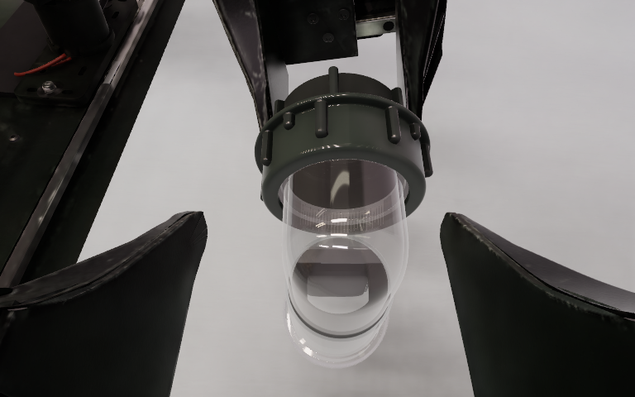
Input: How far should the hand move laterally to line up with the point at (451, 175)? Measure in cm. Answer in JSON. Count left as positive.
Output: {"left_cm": -12.7}
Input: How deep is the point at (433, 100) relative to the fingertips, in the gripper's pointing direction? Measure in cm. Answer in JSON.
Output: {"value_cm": 29.4}
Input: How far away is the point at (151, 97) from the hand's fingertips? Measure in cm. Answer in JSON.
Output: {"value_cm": 37.0}
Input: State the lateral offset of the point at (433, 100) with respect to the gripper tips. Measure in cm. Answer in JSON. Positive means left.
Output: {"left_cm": -12.5}
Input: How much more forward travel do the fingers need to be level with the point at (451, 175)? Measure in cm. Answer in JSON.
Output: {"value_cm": 18.2}
